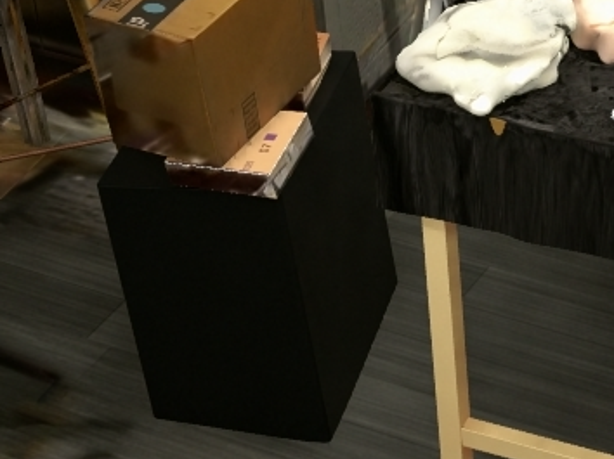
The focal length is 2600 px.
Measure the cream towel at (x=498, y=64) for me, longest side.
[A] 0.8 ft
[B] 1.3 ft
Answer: [A] 0.8 ft
